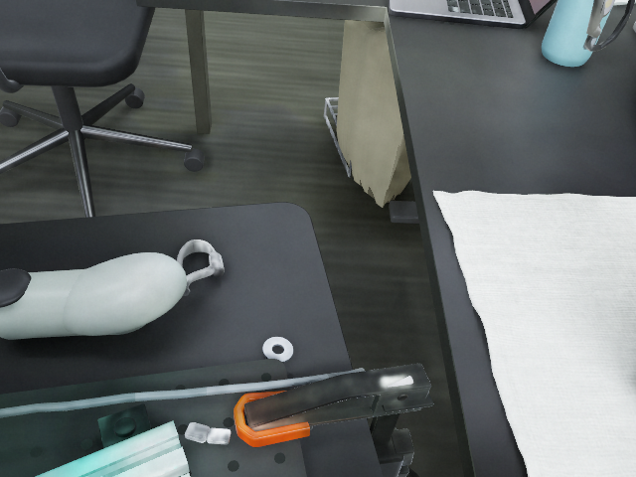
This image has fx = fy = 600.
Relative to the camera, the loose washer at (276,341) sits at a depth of 39cm.
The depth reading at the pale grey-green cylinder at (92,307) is 34cm.
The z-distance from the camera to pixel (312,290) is 42cm.
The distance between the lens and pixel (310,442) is 35cm.
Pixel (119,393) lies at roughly 35cm from the camera.
